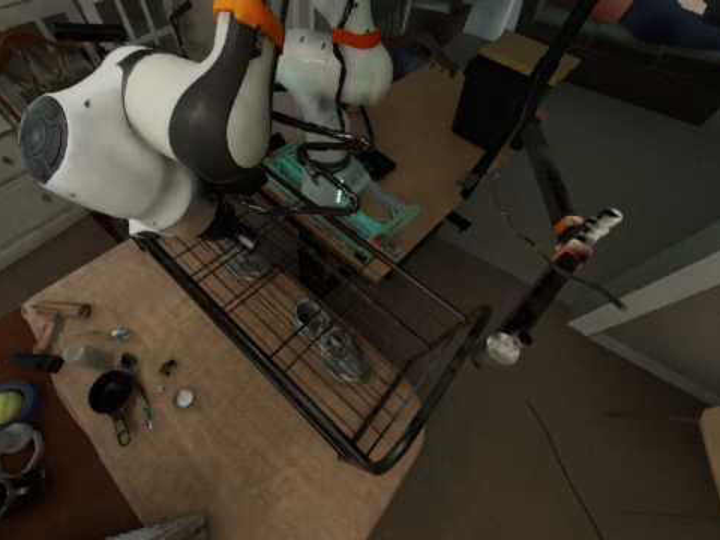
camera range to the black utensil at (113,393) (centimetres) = 63.3
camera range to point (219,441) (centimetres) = 63.1
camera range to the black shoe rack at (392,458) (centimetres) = 33.5
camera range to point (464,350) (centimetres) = 40.8
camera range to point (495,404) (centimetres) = 154.3
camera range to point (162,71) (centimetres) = 24.3
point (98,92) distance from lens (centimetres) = 23.6
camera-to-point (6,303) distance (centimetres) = 137.6
